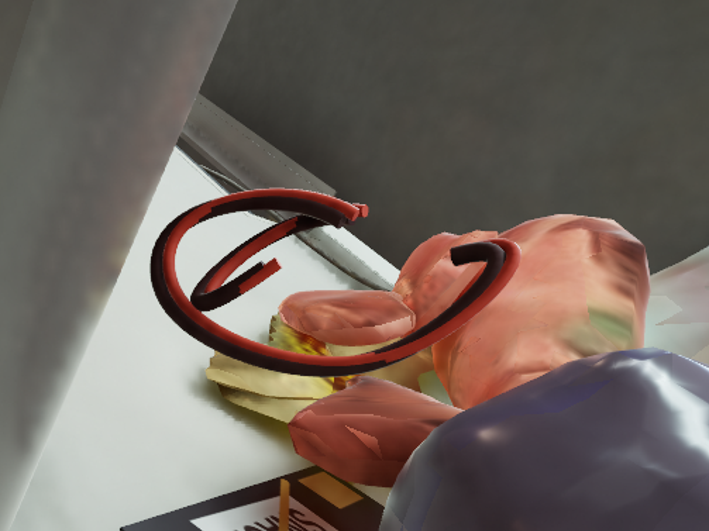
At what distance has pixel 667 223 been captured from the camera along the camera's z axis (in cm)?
46.8

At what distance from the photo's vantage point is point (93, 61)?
0.07 meters

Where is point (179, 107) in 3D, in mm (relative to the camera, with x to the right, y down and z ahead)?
(-27, -23, 88)

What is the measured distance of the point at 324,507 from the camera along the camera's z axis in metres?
0.20

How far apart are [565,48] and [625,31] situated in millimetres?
46

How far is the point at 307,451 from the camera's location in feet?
0.54

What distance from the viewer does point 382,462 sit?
16.8 centimetres

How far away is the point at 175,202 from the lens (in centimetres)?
46.8

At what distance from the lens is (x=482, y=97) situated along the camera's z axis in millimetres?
594

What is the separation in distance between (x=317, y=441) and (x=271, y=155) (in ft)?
1.92

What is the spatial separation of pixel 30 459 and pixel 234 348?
2.10 inches

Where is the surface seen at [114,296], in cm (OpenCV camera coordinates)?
(-11.4, 1.5, 26.1)

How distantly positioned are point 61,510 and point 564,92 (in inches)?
20.57

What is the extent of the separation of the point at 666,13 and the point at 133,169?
1.739 ft

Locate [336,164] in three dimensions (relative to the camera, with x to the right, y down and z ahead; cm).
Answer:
(-2.7, -11.4, 70.1)

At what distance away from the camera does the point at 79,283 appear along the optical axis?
8.5 centimetres

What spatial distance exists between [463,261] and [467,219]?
0.44m

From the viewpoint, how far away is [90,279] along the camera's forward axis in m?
0.09
